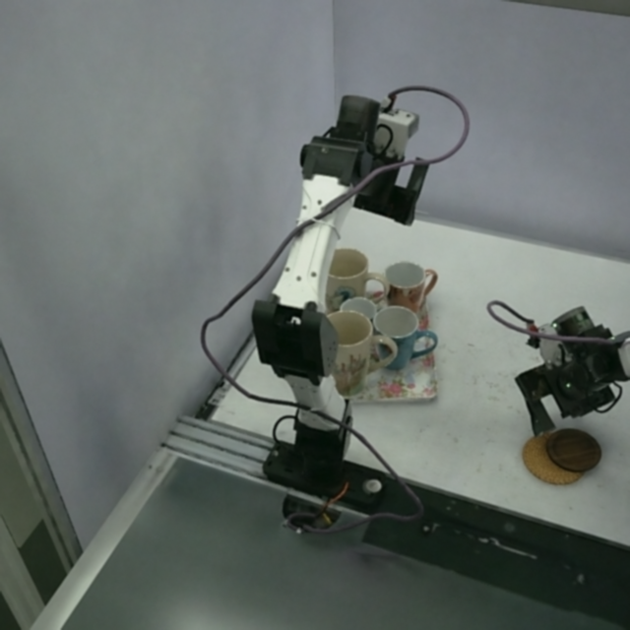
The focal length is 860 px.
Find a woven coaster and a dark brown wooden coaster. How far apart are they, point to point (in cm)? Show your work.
Woven coaster: pixel (542, 471), depth ≈ 143.0 cm
Dark brown wooden coaster: pixel (567, 450), depth ≈ 145.3 cm
Gap across the image ≈ 5.7 cm
Depth gap = 145.3 - 143.0 = 2.3 cm
Straight-line distance = √(gap across the image² + depth gap²) = √(5.7² + 2.3²) = 6.1 cm
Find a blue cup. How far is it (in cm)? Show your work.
Pixel: (409, 334)
Edge pixels: (385, 308), (414, 358)
Size in pixels = √((414 - 385)² + (358 - 308)²) = 58 px
True size ≈ 10.9 cm
Depth = focal length × true size / size in pixels = 860 × 10.9 / 58 = 161.6 cm
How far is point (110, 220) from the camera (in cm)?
120.1
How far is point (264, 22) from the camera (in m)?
1.493
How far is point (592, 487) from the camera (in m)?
1.411
